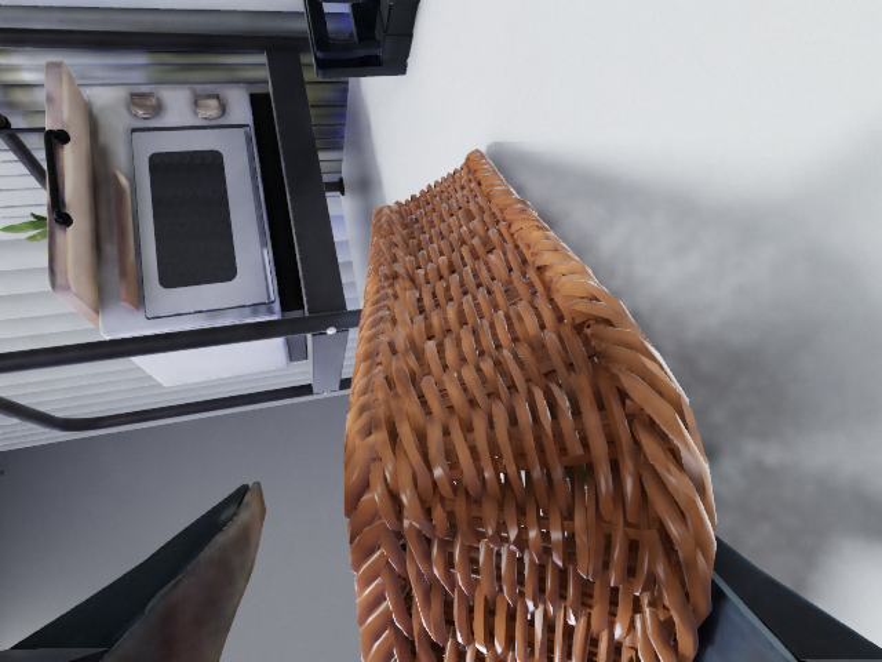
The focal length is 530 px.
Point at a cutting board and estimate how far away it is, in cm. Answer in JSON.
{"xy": [76, 221], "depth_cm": 54.6}
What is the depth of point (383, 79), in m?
0.551
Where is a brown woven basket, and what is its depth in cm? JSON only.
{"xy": [425, 557], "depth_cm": 11.8}
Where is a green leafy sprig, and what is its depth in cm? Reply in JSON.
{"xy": [37, 236], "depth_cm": 58.9}
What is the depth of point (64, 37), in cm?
58.4
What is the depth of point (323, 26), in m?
0.439
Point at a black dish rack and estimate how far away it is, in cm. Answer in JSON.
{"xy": [371, 25], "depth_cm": 46.0}
